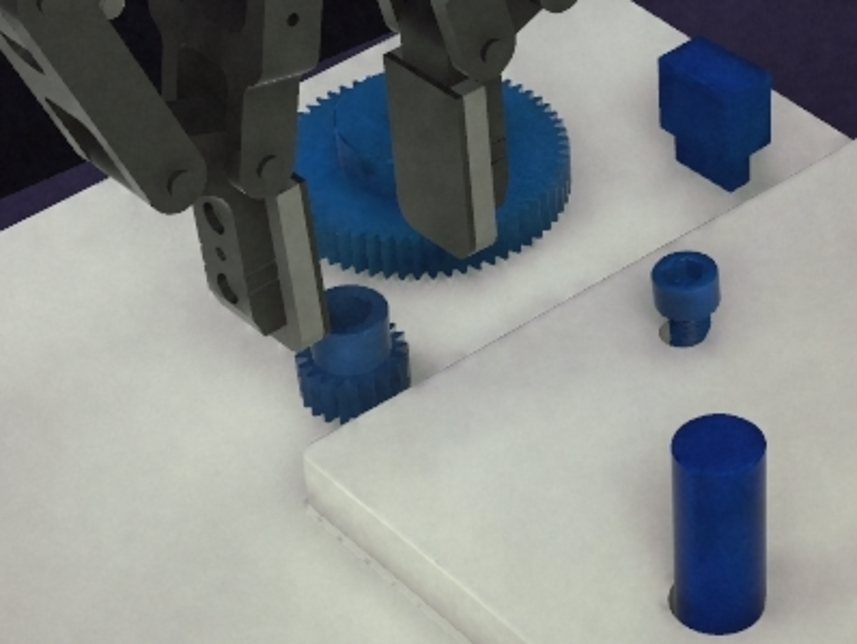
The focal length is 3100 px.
(1) What's the blue rectangular block's width? Reply in plain English.
Solution: 2.6 centimetres wide.
(2) Distance of the blue rectangular block from the lens? Reply in plain English.
Solution: Roughly 63.3 centimetres from the viewpoint.
(3) Could you tell me the width of the small blue cylinder at column 685, row 306? Reply in plain English.
Solution: Probably around 1.3 centimetres.
(4) Give me the depth of the small blue cylinder at column 685, row 306. Reply in plain English.
Solution: Maybe 58.1 centimetres.
(5) The small blue cylinder at column 685, row 306 — real length? Reply in plain English.
Solution: Somewhere around 1.8 centimetres.
